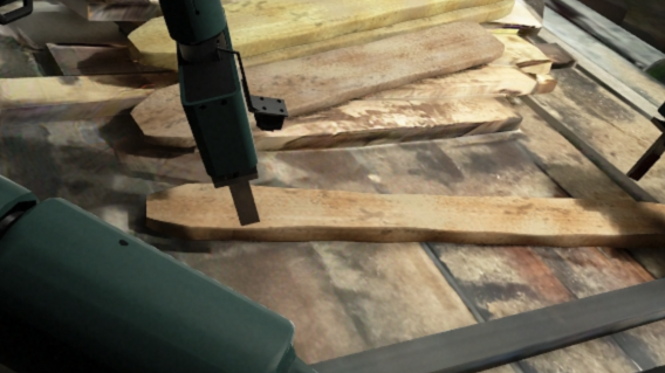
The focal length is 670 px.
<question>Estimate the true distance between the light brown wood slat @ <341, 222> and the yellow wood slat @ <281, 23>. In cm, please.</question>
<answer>Roughly 30.9 centimetres</answer>
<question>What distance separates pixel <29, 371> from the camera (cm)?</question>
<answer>Roughly 24.6 centimetres</answer>
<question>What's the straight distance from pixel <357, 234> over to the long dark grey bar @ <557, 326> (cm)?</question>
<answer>Roughly 20.9 centimetres</answer>
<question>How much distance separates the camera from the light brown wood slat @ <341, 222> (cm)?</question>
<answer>Roughly 67.7 centimetres</answer>
